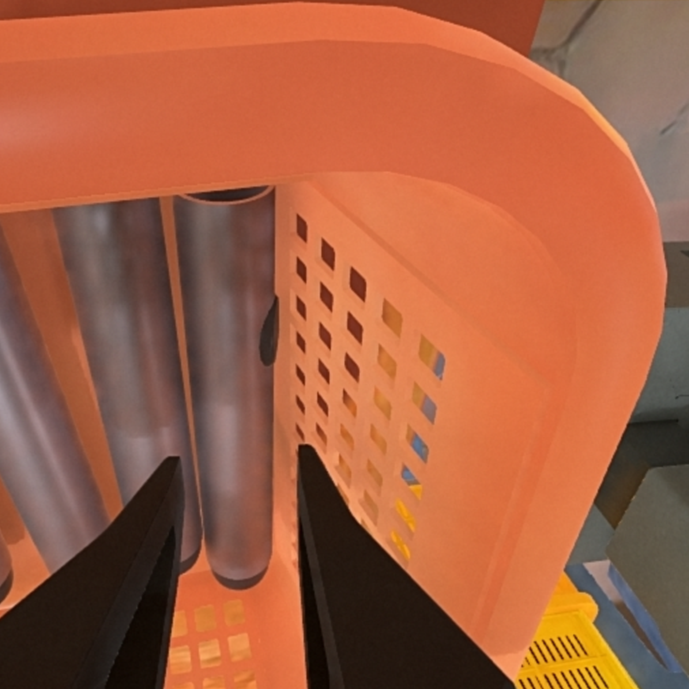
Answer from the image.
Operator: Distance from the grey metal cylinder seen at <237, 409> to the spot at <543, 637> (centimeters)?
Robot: The distance is about 105.3cm.
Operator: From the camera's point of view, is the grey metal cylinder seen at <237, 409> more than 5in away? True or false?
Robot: true
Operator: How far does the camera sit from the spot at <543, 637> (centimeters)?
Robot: 106.5cm, roughly.
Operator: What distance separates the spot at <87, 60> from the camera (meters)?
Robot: Looks like 0.048m.
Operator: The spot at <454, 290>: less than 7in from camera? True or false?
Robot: true
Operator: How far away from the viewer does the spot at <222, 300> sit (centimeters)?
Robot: Looks like 14.7cm.
